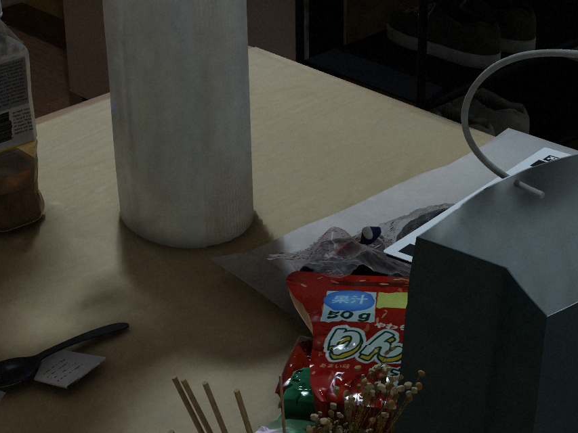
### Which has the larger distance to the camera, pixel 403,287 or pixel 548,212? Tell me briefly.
That's pixel 403,287.

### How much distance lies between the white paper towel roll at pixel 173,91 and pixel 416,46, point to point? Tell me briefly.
Roughly 1.562 metres.

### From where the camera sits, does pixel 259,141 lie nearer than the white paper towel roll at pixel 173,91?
No.

